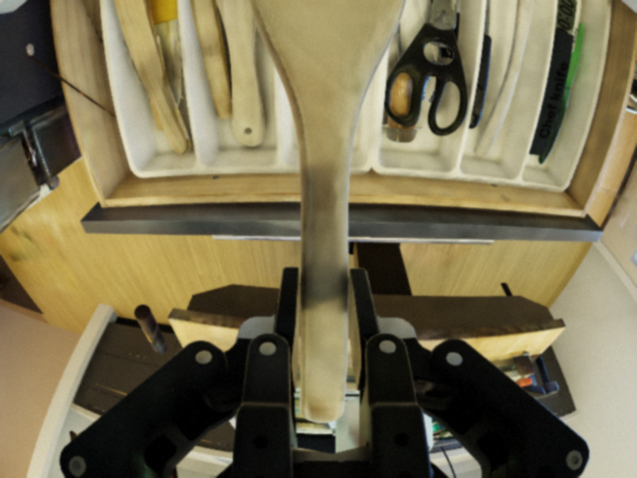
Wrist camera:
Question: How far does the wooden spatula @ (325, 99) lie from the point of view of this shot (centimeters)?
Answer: 8.8 cm

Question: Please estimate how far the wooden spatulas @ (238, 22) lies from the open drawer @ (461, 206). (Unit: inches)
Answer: 11.2 in

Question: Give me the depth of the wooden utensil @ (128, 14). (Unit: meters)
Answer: 0.183 m

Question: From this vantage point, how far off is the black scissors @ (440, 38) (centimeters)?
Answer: 21.0 cm

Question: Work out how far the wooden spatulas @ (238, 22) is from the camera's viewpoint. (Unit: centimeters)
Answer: 20.7 cm

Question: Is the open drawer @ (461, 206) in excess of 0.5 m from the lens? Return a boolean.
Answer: false

